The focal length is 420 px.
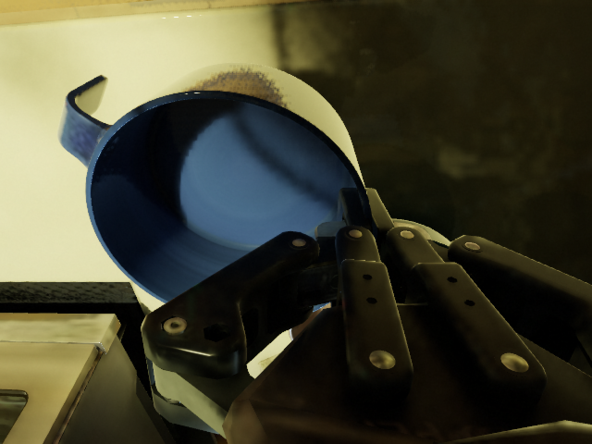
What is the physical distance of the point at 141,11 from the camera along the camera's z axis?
8.26 inches

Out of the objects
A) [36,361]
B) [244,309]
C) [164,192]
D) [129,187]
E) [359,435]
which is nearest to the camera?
[359,435]

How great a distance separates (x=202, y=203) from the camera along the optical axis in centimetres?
20.8

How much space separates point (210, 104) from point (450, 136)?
0.135m

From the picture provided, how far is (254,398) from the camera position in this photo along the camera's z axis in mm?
79

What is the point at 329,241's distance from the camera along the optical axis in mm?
139

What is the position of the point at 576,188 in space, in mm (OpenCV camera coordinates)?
(161, -19, 251)

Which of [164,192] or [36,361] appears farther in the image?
[36,361]

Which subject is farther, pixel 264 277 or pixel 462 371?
pixel 264 277

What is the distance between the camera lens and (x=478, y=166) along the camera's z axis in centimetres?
24.6

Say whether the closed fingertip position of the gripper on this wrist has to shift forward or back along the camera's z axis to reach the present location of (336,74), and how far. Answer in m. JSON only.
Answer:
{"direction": "forward", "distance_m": 0.038}

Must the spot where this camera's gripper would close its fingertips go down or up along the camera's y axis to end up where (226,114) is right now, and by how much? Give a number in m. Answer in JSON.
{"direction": "up", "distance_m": 0.041}

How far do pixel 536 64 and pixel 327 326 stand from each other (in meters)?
0.186

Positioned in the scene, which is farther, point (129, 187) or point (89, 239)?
point (89, 239)

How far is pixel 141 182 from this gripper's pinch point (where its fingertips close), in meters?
0.097

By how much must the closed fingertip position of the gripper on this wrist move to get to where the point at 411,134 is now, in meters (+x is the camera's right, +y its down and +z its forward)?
(0.039, -0.043, 0.057)

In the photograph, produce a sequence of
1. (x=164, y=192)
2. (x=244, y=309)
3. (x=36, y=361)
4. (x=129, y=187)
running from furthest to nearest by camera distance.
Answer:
1. (x=36, y=361)
2. (x=164, y=192)
3. (x=129, y=187)
4. (x=244, y=309)

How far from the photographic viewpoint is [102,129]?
140mm

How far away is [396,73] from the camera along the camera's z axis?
21.6cm

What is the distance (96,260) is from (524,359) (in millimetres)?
302

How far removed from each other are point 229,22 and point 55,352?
249mm

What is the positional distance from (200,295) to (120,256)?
0.088 meters

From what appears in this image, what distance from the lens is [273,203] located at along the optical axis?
20.5cm

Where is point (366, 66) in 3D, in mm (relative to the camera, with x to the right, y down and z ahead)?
(35, -79, 214)

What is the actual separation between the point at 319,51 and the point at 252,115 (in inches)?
2.35

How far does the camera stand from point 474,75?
21.5 cm

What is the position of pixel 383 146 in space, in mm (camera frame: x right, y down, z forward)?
(49, -43, 241)
